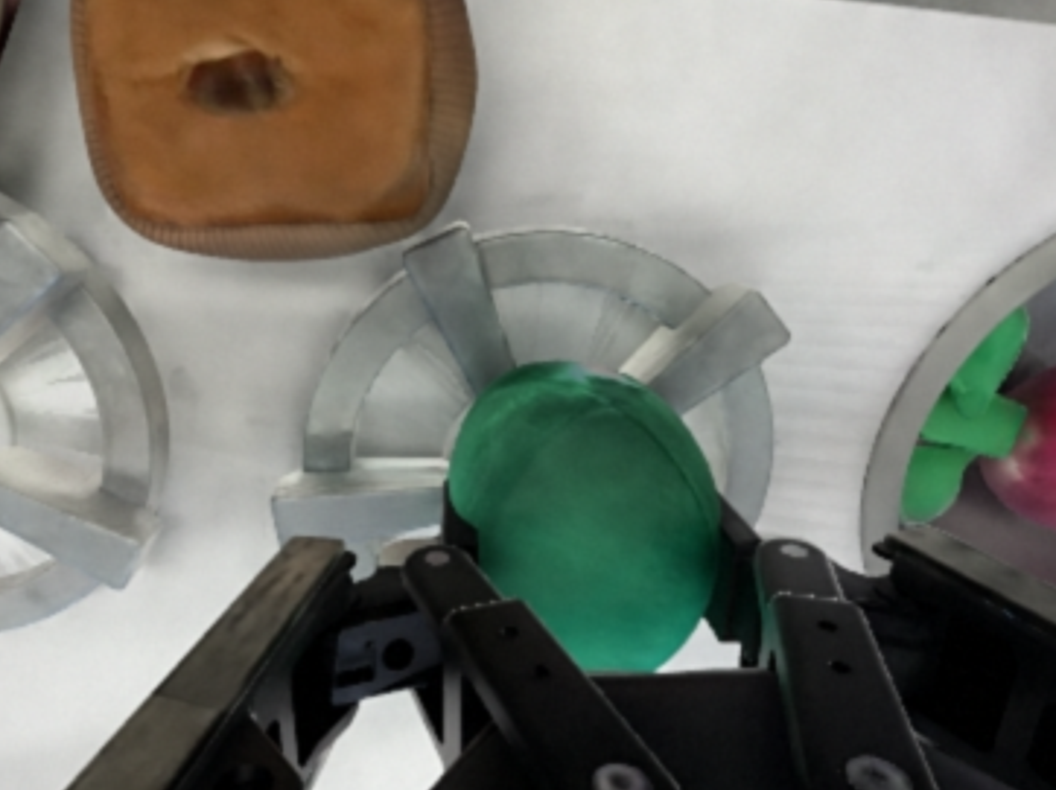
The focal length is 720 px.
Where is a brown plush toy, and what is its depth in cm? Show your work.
Location: (313, 7)
Endpoints: (78, 115), (472, 36)
Size in pixels = √((472 - 78)² + (115 - 36)²) = 402 px
Real size ≈ 7.2 cm
Depth = focal length · real size / size in pixels = 720 · 7.2 / 402 = 12.9 cm
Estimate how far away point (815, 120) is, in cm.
18.0
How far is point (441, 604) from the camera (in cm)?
10.8
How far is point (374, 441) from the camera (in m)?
0.203
